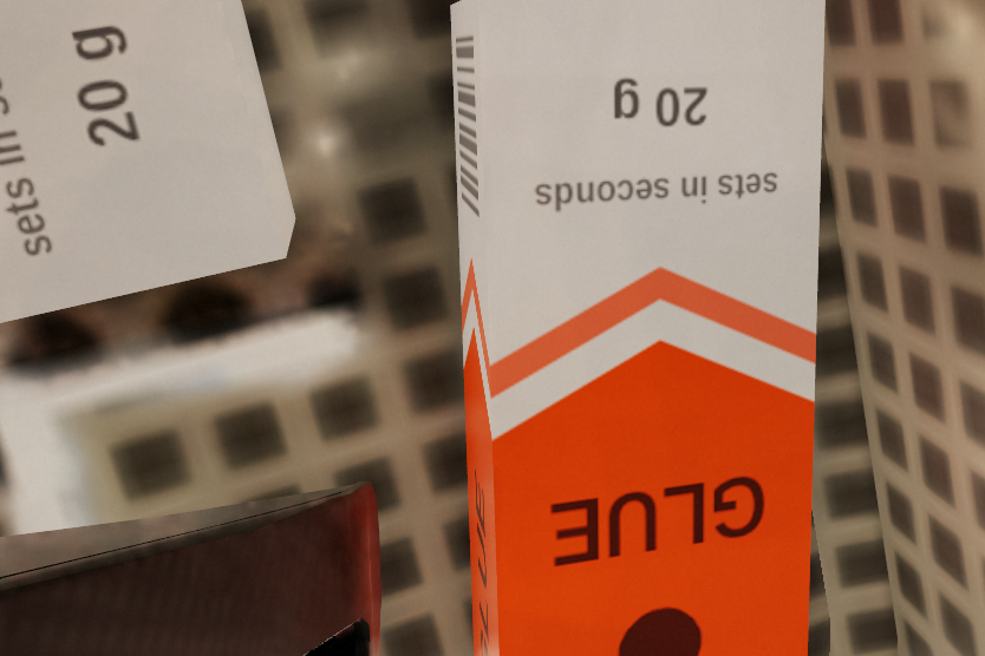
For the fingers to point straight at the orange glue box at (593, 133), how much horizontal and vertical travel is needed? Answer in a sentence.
Correction is 0.8 cm left and 3.4 cm up.
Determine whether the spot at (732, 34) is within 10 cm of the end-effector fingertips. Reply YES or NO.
YES
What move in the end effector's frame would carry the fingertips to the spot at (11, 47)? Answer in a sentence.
It's 5.8 cm left, 4.2 cm up and 1.0 cm forward in the gripper's frame.
